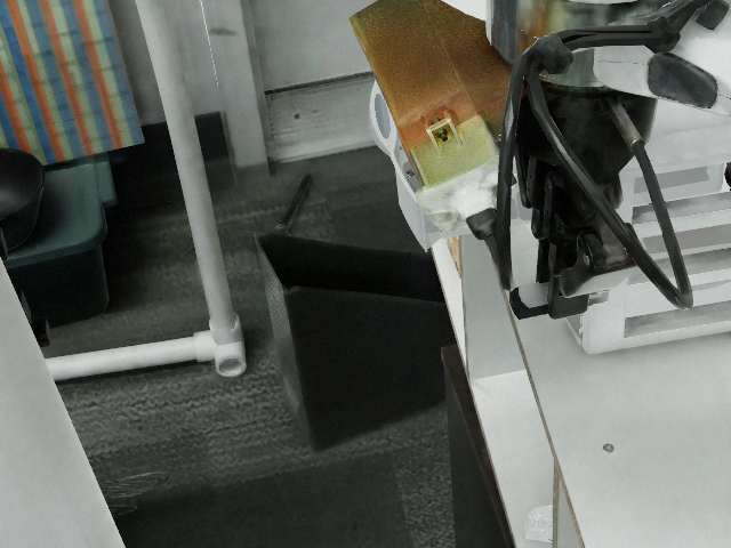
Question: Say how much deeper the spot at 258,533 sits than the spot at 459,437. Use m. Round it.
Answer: 0.5 m

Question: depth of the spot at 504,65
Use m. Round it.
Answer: 0.7 m

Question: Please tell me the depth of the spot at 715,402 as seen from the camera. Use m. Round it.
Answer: 1.0 m

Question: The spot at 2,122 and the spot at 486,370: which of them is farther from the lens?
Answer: the spot at 2,122

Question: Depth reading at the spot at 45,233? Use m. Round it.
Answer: 2.0 m

